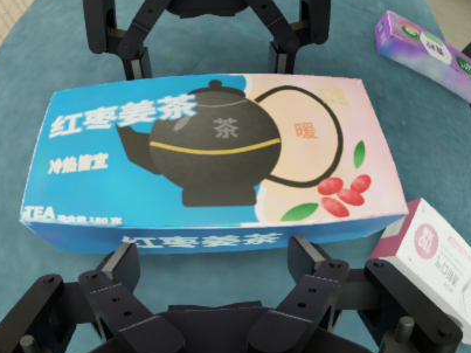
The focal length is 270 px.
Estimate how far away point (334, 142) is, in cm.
14.1
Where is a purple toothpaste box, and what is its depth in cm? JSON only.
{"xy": [438, 62], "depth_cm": 26.4}
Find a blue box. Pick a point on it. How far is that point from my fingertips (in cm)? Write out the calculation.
Where the fingertips would meet: at (212, 253), depth ≈ 15.0 cm
Blue box: at (267, 159), depth ≈ 13.4 cm
Ahead = object depth - fingertip depth = 13.4 - 15.0 = -1.6 cm
Right of the fingertips ≈ 2.8 cm
Down from the fingertips ≈ -5.2 cm
Total distance = sqrt(ahead^2 + right^2 + down^2) = sqrt((-1.6)^2 + 2.8^2 + (-5.2)^2) = 6.1 cm
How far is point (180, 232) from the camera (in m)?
0.123
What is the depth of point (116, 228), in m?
0.117
